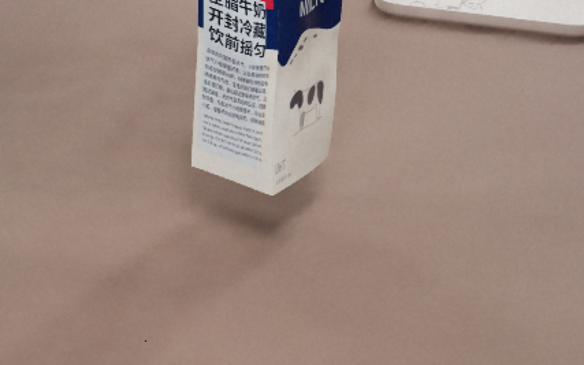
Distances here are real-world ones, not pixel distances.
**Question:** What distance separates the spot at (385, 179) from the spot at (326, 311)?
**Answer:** The estimated distance from the spot at (326, 311) to the spot at (385, 179) is 0.196 m.

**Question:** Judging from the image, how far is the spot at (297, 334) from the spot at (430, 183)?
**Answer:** The Euclidean distance from the spot at (297, 334) to the spot at (430, 183) measures 0.236 m.

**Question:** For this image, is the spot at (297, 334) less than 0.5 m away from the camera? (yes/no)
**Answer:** no

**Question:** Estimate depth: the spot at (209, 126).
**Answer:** Looking through the camera, the spot at (209, 126) is about 1.114 m away.

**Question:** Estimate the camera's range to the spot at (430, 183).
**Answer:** Along the camera's viewing axis, the spot at (430, 183) is 1.216 m out.

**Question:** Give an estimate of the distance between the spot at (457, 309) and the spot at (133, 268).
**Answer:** The segment joining the spot at (457, 309) and the spot at (133, 268) has a length of 0.220 m.

